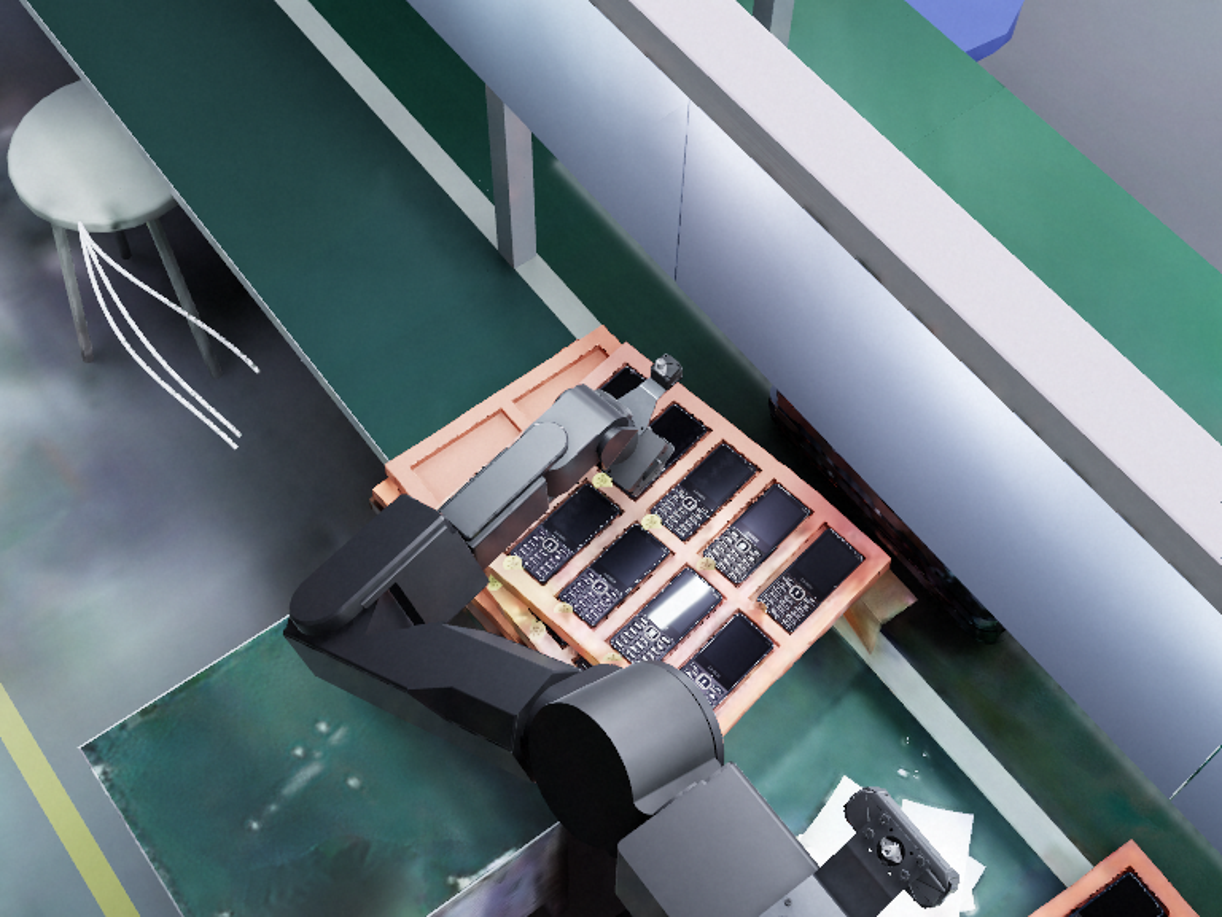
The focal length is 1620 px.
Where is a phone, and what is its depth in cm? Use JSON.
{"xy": [818, 569], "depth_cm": 179.4}
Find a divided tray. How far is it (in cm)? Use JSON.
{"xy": [1071, 895], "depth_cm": 171.1}
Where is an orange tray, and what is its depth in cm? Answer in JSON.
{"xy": [632, 513], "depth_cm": 181.9}
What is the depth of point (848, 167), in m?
1.033
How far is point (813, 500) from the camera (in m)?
1.831
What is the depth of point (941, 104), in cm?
230.9
